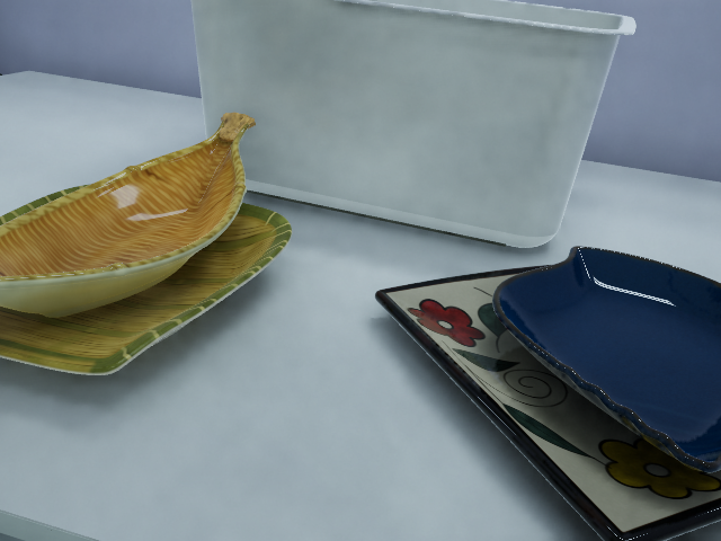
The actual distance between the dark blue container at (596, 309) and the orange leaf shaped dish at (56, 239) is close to 32.2 cm.
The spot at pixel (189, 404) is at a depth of 33.3 cm.
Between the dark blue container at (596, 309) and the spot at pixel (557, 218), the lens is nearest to the dark blue container at (596, 309).
